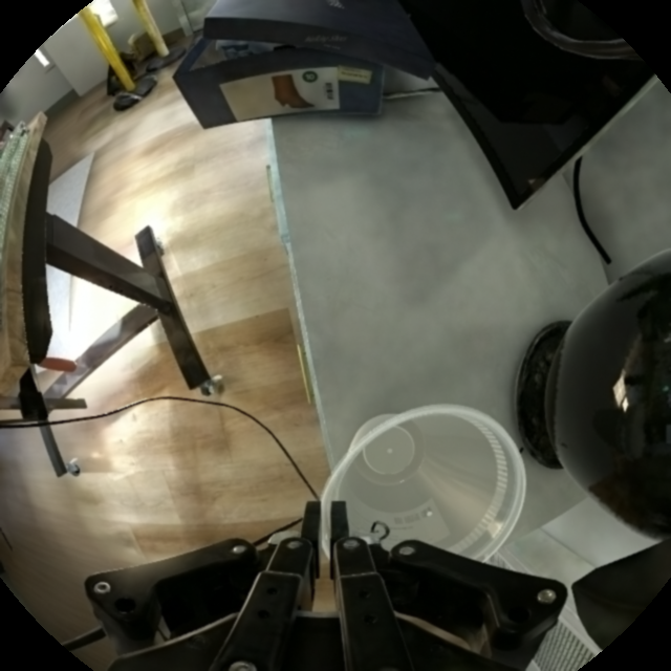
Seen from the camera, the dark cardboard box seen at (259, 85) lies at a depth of 25.9 cm.
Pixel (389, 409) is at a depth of 27.1 cm.
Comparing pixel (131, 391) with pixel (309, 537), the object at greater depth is pixel (131, 391).
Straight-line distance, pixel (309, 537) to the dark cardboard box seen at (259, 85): 44.2 cm.
